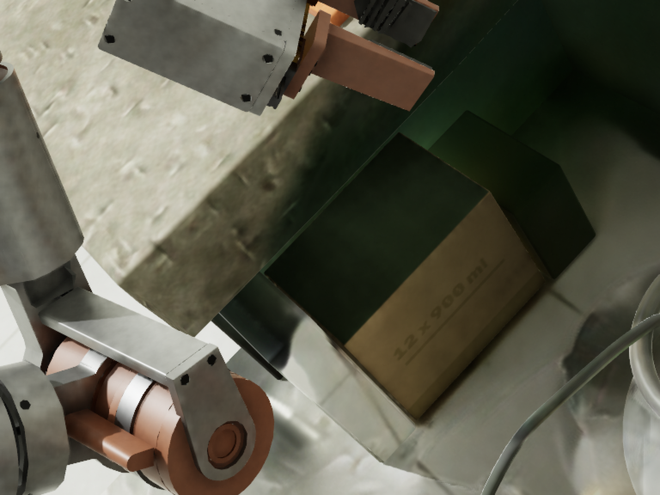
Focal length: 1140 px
> What's the camera depth reading for the gas hose at pixel (606, 359)? Tell me briefly.
Maybe 0.99 m.
> How far is it from the spot at (477, 375) over to the gas hose at pixel (606, 359)? Tell me briefly.
Looks like 0.69 m.
> Distance, the spot at (633, 210) to the spot at (575, 98)? Tell me briefly.
Just about 0.25 m.
> Pick the nearer of the spot at (233, 271) and the spot at (320, 479). Tell me briefly.
Looks like the spot at (233, 271).
> How far into the scene is the spot at (633, 210), counting from the camera? Tell me briefly.
1.70 m from the camera.
> Work out whether the spot at (333, 296) or the spot at (575, 98) is the more distant one. Answer in a sentence.
The spot at (575, 98) is farther.
> I'd like to know which is nearer the camera: the spot at (151, 287) or the spot at (477, 375). Answer in a sentence.
The spot at (151, 287) is the nearer one.
